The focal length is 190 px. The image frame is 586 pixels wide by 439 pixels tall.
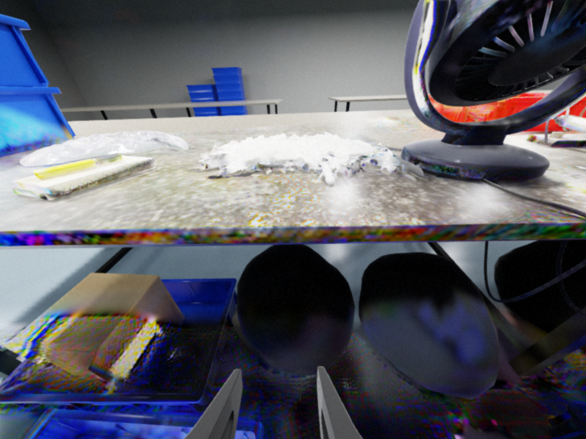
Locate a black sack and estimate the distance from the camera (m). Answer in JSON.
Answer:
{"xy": [277, 304], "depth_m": 0.570}

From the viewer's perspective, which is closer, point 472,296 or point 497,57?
point 497,57

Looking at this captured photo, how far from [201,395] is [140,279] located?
1.426 ft

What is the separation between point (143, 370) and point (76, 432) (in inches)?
7.84

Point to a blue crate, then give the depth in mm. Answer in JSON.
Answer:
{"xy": [205, 324], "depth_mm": 852}

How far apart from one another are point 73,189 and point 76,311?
57.9 centimetres

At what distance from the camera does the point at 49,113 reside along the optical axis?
0.58m

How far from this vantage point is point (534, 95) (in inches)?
26.09

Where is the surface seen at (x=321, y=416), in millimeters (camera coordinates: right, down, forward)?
(12, 86, 84)

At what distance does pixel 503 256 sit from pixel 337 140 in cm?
111.5

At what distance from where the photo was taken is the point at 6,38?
497 millimetres

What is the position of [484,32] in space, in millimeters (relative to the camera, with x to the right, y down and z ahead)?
(211, -208, 217)

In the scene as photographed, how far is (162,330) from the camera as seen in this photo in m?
0.74

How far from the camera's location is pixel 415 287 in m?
0.59

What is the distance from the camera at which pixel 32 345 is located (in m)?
0.55

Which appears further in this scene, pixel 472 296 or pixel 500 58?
pixel 472 296

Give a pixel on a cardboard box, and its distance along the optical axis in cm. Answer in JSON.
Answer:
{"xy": [103, 330], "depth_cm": 54.8}

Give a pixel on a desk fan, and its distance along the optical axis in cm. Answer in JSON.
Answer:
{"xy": [500, 50], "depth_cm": 24.0}

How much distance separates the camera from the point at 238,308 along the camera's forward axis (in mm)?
638

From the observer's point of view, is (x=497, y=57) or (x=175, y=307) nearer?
(x=497, y=57)

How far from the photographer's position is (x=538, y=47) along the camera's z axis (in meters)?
0.22
